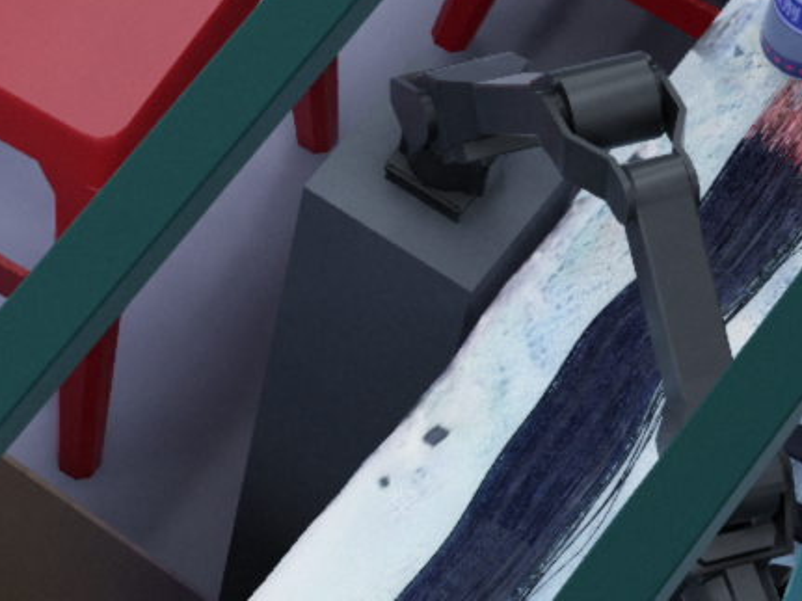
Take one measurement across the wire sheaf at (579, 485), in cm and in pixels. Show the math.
Actual size: about 3.8 cm
Edge pixels: (560, 472), (606, 505)
Size in pixels = sqrt((606 - 560)^2 + (505 - 472)^2) = 57 px
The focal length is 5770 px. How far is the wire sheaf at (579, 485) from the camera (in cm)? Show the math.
Distance from the camera = focal length * actual size / size in pixels = 5770 * 3.8 / 57 = 384.7 cm
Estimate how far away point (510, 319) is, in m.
3.961
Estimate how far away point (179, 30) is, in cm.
447.1
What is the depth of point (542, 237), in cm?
407.6
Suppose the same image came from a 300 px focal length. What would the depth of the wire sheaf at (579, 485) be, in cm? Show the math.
Distance from the camera = focal length * actual size / size in pixels = 300 * 3.8 / 57 = 20.0 cm
